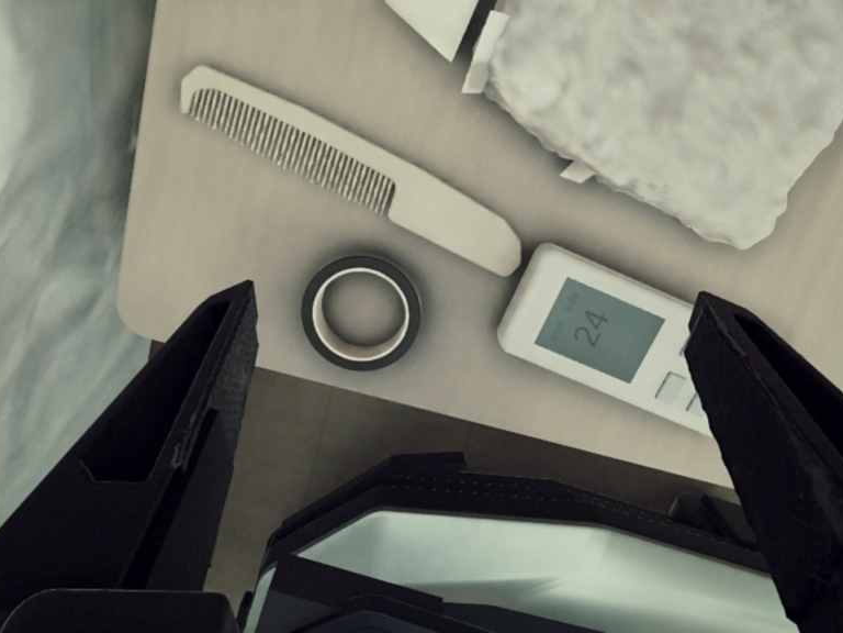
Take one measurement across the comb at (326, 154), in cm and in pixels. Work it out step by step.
Physical size ≈ 16.2 cm
Endpoints: (182, 82), (521, 252)
Apparent size = √((521 - 182)² + (252 - 82)²) = 379 px
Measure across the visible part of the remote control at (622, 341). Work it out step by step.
Physical size ≈ 5.1 cm
Endpoints: (602, 391), (646, 284)
Apparent size = √((646 - 602)² + (391 - 284)²) = 116 px
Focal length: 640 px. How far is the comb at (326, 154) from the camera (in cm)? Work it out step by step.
Distance from the camera = focal length · physical size / apparent size = 640 · 16.2 / 379 = 27.4 cm
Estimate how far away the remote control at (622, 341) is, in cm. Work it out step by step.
Distance from the camera = focal length · physical size / apparent size = 640 · 5.1 / 116 = 28.1 cm
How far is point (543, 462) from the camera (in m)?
0.867
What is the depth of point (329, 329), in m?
0.303
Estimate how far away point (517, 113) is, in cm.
25.3
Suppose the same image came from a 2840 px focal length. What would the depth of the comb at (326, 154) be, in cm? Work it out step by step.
Distance from the camera = focal length · physical size / apparent size = 2840 · 16.2 / 379 = 121.4 cm
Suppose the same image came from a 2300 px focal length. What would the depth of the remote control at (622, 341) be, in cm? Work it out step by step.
Distance from the camera = focal length · physical size / apparent size = 2300 · 5.1 / 116 = 101.1 cm
